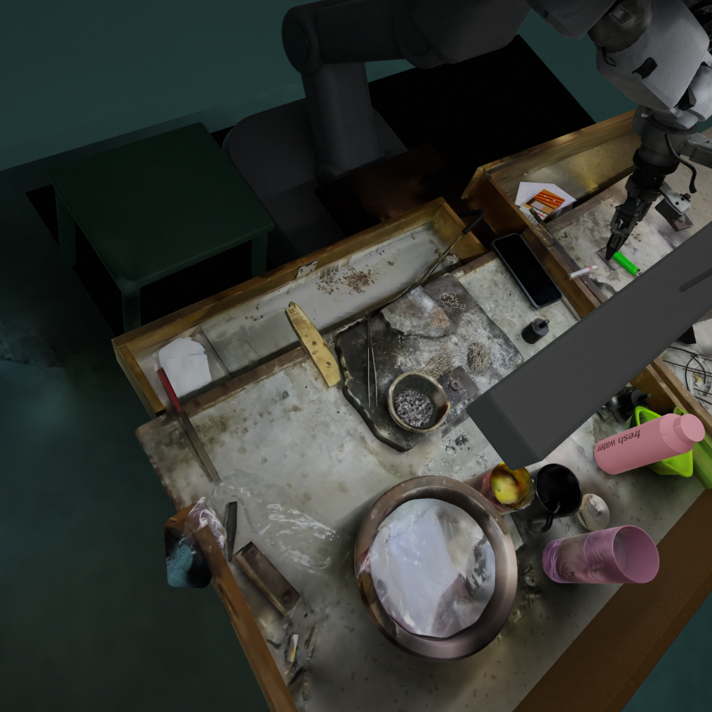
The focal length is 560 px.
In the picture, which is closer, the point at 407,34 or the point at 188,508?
the point at 188,508

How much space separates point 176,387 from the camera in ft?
3.082

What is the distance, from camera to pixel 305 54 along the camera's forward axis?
55.68 inches

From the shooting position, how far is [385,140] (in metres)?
1.791

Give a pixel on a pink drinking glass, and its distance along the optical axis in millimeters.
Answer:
(600, 560), 762 millimeters

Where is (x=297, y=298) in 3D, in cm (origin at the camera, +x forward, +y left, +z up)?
(109.6, 11.5, 11.2)

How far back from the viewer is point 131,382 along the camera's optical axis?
926mm

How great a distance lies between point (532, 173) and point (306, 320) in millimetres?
842

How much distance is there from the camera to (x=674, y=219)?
932 millimetres

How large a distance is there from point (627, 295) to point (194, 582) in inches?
24.21

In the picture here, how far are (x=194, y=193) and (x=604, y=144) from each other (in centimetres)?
112.8

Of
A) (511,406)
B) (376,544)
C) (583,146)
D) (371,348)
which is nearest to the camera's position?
(511,406)

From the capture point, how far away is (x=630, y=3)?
616 mm

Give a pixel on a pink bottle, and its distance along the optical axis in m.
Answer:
[616, 456], 0.947 m

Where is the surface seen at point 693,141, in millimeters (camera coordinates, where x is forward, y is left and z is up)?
(864, -519, 330)

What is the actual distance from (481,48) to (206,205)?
69.4cm

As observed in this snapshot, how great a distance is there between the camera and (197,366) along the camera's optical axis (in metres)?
0.968

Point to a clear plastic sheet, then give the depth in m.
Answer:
[295,524], 0.790 m

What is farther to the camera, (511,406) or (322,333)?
(322,333)

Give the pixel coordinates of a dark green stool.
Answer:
[121,203]

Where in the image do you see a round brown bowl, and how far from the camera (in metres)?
(452, 554), 0.775 metres

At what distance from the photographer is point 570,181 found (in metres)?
1.464
